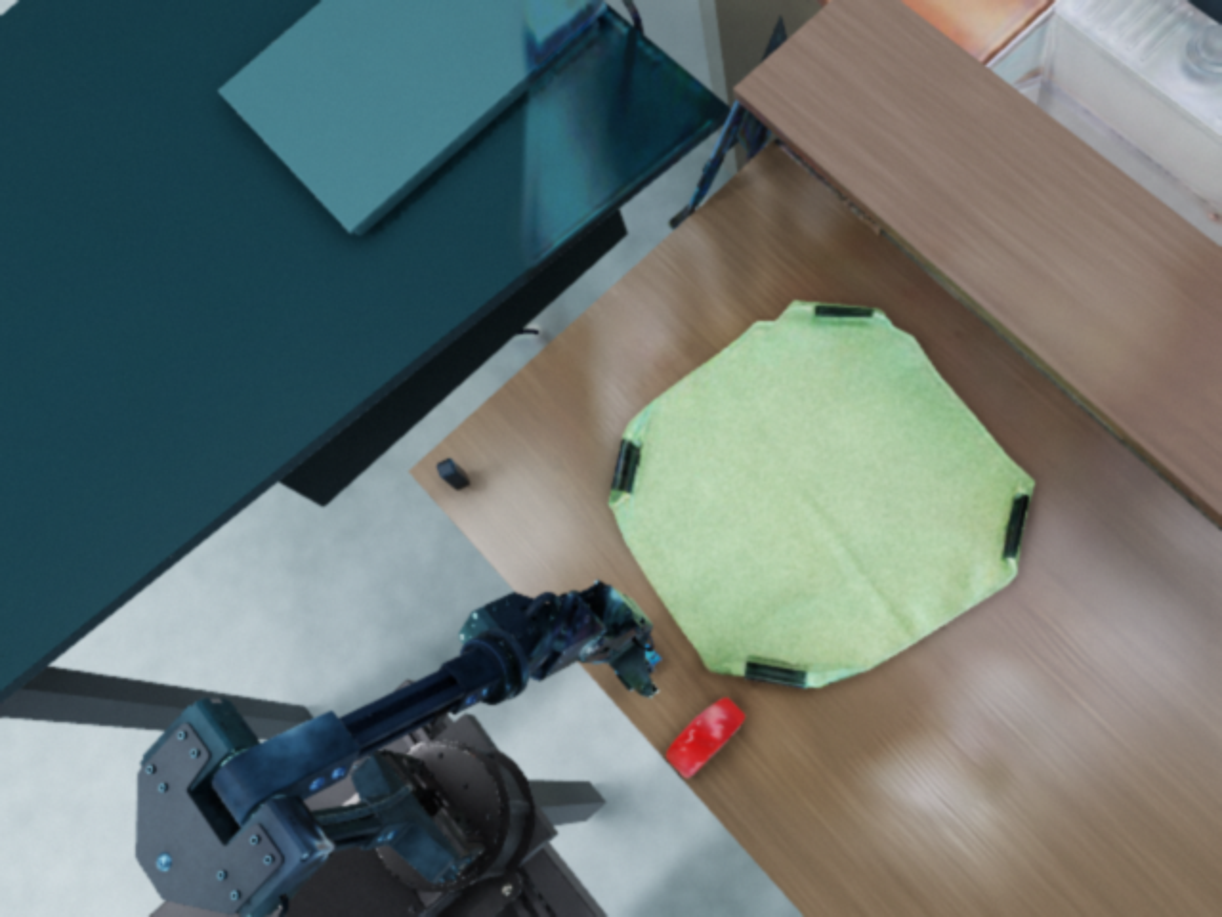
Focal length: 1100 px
(1) Can the hand, opened 30 inches, get around the green cloth? Yes or no?
Solution: Yes.
